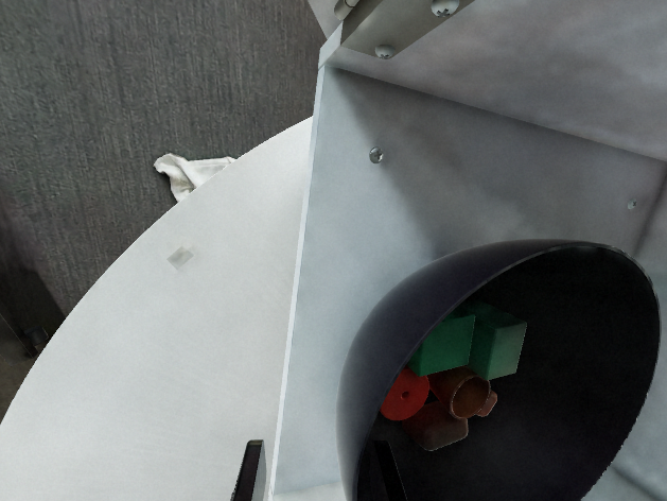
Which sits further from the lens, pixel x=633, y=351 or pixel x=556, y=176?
pixel x=556, y=176
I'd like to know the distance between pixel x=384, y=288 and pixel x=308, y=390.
approximately 7.3 cm
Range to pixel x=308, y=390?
approximately 16.6 cm
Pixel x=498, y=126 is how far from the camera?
approximately 17.7 cm
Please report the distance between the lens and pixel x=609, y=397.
approximately 17.8 cm
